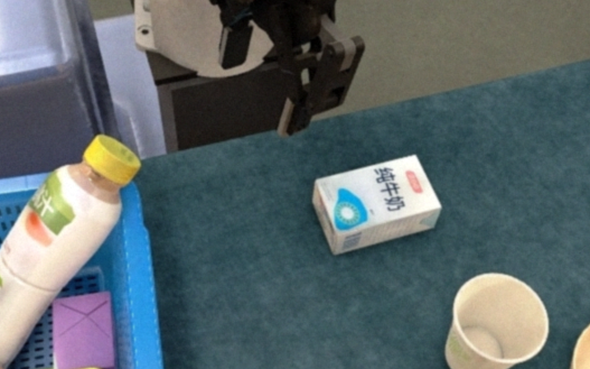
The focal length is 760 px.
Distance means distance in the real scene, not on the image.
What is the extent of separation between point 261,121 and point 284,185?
18.2 centimetres

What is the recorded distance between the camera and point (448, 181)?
0.79 meters

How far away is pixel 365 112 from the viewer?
83.1 centimetres

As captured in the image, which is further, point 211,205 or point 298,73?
point 211,205

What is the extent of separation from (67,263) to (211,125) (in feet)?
1.14

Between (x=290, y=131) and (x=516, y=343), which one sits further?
(x=516, y=343)

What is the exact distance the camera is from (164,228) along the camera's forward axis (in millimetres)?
740

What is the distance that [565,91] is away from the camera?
864 millimetres

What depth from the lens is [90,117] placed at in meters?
0.90

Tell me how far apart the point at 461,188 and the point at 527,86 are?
16.9cm

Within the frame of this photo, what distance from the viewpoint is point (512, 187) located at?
2.588 feet

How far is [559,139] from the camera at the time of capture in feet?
2.71

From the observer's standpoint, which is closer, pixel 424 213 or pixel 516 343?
pixel 516 343

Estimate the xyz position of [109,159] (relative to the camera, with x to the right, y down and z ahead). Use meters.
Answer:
(-0.141, -0.019, 0.580)

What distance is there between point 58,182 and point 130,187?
2.69 inches

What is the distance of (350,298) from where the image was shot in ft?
2.33

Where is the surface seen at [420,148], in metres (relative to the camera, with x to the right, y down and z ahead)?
(0.133, -0.038, 0.809)
